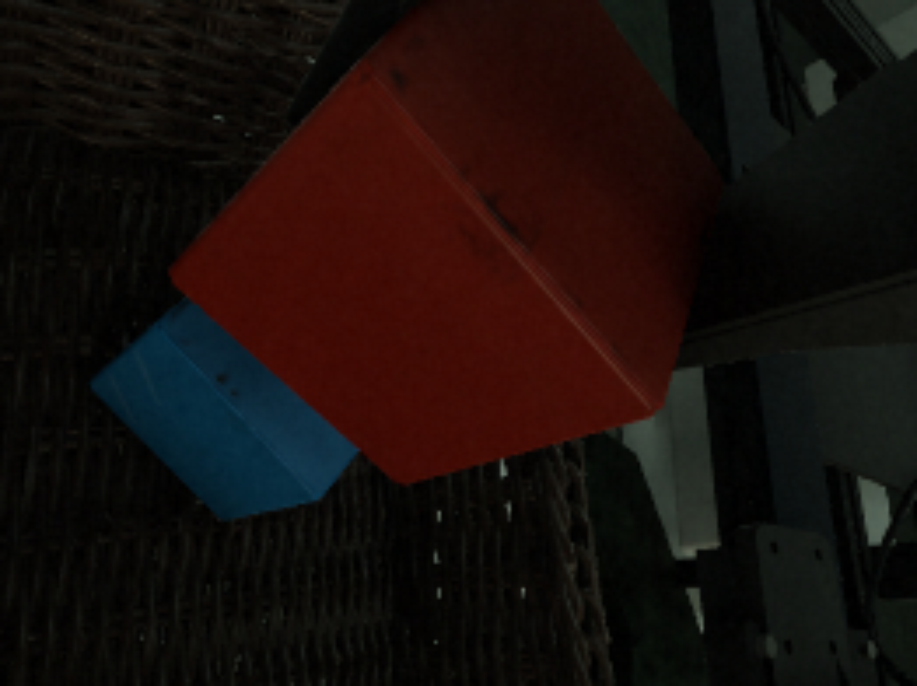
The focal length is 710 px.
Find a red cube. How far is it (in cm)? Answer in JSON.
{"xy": [439, 271], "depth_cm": 7.8}
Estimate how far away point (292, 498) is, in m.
0.16
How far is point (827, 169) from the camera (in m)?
0.10
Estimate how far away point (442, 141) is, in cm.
6.9
